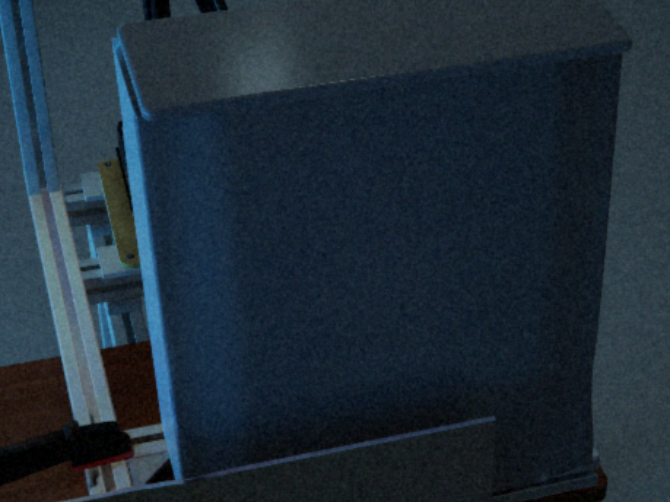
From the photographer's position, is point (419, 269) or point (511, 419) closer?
point (419, 269)

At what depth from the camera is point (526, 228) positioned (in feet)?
4.113

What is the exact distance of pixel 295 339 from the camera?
1256mm

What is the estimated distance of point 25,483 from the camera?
1.488 metres

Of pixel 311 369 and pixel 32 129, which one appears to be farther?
pixel 32 129

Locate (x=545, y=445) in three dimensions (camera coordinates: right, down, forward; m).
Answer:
(0.192, 0.178, 1.394)

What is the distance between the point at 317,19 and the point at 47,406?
1.878 ft

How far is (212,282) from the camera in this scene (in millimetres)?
1206

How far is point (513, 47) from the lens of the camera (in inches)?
46.03

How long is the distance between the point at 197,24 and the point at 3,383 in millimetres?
560

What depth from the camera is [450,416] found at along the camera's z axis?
1355mm

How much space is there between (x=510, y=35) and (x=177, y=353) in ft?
1.210

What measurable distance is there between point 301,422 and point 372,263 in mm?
169

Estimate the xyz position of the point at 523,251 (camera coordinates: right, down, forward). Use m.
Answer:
(0.157, 0.001, 1.267)

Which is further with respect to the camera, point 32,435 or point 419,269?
point 32,435

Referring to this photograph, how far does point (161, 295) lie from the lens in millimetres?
1207

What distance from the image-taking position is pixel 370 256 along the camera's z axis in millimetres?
1228
